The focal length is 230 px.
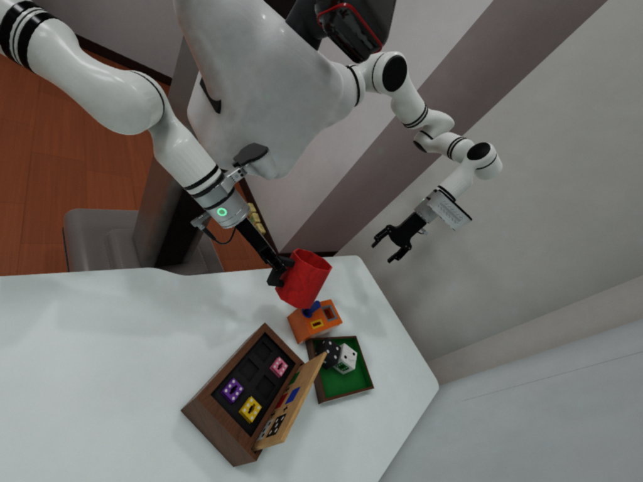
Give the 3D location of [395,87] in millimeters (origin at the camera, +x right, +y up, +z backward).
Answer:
(172, 354, -538)

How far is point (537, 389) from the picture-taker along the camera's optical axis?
520mm

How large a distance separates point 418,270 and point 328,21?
89.4cm

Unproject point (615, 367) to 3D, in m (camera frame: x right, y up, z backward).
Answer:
(0.570, -0.246, -0.453)

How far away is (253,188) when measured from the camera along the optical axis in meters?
1.995

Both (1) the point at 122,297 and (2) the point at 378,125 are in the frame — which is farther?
(2) the point at 378,125

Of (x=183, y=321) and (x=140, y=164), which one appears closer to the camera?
(x=183, y=321)

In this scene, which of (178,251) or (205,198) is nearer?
(205,198)

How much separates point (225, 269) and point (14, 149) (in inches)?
46.26

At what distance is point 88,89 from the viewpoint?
222 mm

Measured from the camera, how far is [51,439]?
0.295 meters

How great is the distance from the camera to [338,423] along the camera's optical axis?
0.530 metres

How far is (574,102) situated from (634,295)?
0.563m

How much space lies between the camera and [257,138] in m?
0.438

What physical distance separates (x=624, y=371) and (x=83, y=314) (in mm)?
960

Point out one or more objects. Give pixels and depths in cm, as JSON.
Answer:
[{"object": "brown box", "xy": [225, 425], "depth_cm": 33.9}, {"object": "cup", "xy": [297, 286], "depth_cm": 48.4}, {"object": "lid", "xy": [303, 386], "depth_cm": 37.8}, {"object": "white die", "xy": [350, 358], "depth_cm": 59.9}]

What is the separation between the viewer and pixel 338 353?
587 mm

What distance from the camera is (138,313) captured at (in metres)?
0.432
